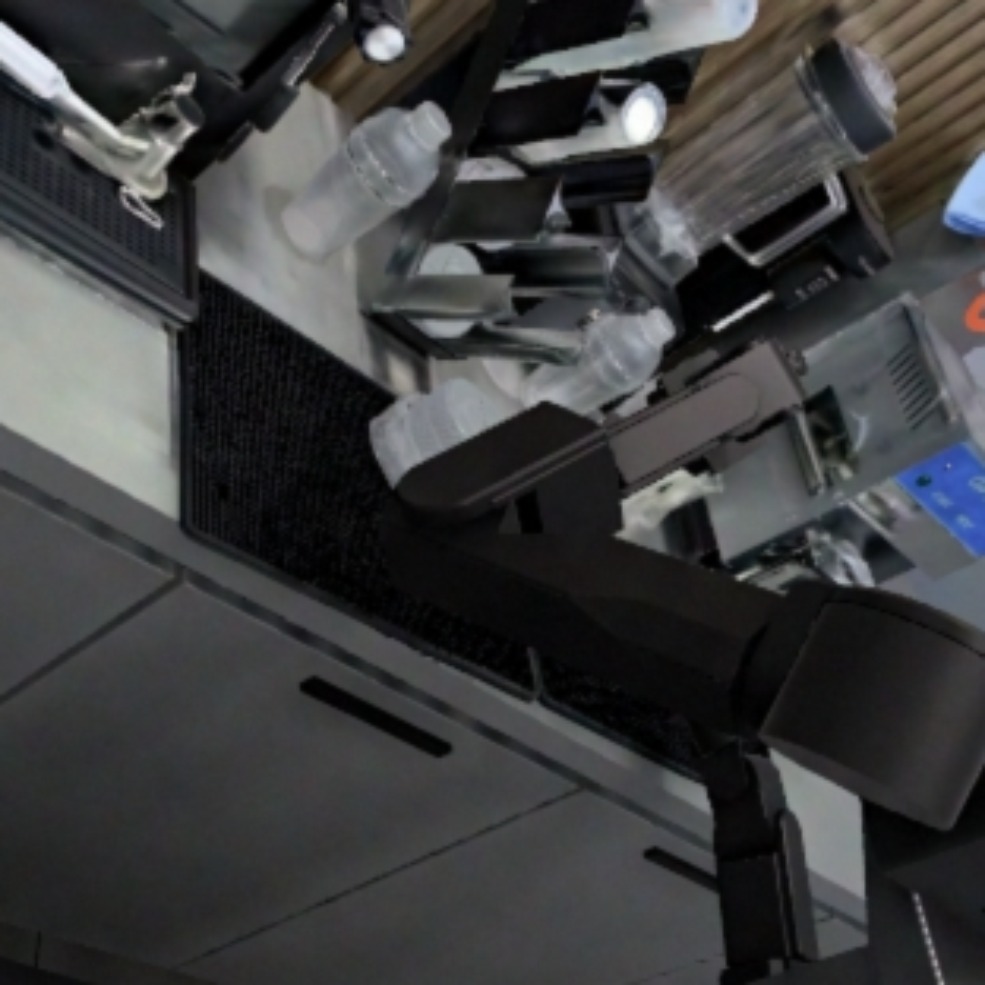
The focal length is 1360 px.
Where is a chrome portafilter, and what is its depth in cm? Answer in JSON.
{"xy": [118, 149], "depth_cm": 113.3}
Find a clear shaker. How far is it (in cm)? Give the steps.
Position in the image: (355, 175)
Edges: (289, 236), (419, 139)
Apparent span = √((419 − 289)² + (236 − 139)²) = 162 px
True span ≈ 16.9 cm
Depth = focal length × true span ÷ apparent span = 1360 × 16.9 ÷ 162 = 141.9 cm
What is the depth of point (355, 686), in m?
1.302
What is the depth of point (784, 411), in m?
1.147
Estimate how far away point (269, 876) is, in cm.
164.4
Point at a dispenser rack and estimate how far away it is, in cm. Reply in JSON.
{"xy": [554, 184], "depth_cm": 129.9}
